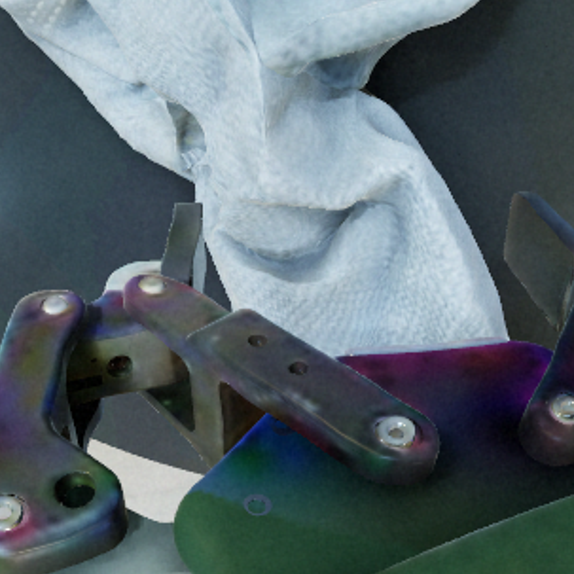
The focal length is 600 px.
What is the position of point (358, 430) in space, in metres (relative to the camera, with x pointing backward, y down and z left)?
(-0.077, 0.019, -0.010)

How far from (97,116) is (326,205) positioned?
14.4 cm

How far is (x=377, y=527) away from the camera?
7.1 cm

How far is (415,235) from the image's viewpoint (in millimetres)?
212

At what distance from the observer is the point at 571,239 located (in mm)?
133

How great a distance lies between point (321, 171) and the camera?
0.639 feet

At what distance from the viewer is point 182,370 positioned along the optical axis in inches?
4.71

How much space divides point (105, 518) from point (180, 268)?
6.5cm

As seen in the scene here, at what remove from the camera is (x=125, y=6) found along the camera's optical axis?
0.681ft

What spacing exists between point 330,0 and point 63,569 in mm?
179

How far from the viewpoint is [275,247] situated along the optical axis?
0.234 metres

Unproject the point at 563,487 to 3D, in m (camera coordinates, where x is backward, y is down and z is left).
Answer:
(-0.074, 0.029, -0.038)

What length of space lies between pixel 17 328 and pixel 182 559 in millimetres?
53

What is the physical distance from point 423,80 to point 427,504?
0.200 metres

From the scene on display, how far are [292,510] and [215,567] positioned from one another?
0.013 m

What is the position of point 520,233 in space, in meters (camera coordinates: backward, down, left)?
(-0.156, -0.013, -0.065)

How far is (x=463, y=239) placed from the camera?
8.31 inches

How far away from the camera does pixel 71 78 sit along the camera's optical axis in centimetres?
26.8
